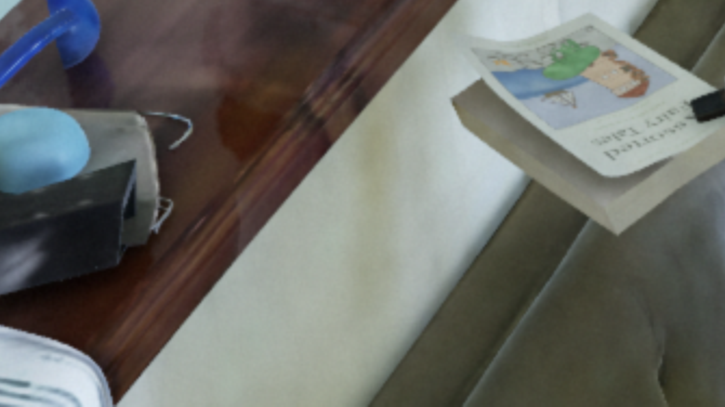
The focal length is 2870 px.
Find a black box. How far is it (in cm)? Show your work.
Pixel: (68, 245)
Edges: (49, 184), (75, 276)
Span in the image = sqrt((75 - 49)^2 + (276 - 184)^2) = 96 px
Real span ≈ 5.9 cm
Depth = focal length * real span / span in the image = 2870 * 5.9 / 96 = 176.4 cm
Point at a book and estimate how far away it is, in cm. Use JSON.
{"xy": [559, 120], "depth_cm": 195.3}
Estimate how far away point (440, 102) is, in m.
2.21
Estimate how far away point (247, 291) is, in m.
1.98
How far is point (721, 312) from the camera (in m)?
2.33
